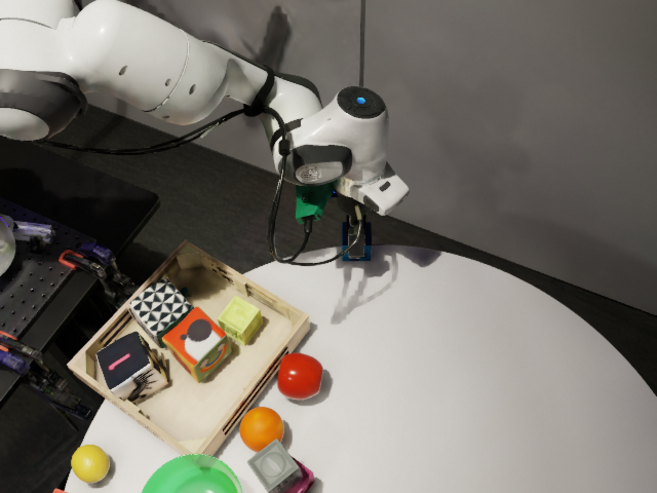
Range to the surface at (291, 315)? [mm] Digits only.
Answer: 1139
Find the depth of the green block located at (234, 318). [mm] Digits only.
Answer: 1134
From where this photo was taken, how far away is the patterned cube located at (192, 336)? [mm] Digits only.
Answer: 1088
What's the camera's distance to the surface at (199, 324)? [mm] Digits only.
Answer: 1098
camera to the surface at (169, 230) distance pls
[mm] Digits only.
Answer: 2206
